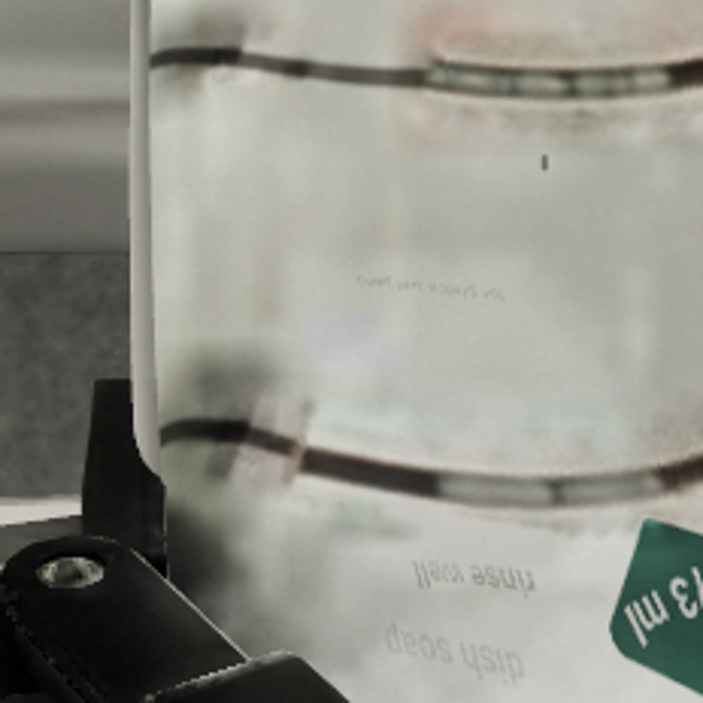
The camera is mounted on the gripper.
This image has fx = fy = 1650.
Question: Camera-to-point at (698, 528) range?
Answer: Maybe 14.3 cm.

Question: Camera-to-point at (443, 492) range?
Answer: Maybe 14.0 cm.

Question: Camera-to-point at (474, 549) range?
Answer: Maybe 14.1 cm.

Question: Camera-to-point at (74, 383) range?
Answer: Maybe 65.1 cm.

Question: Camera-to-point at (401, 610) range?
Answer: Maybe 14.0 cm.

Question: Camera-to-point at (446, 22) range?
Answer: Maybe 14.1 cm.

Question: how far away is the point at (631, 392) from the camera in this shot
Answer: That's 14.2 cm.

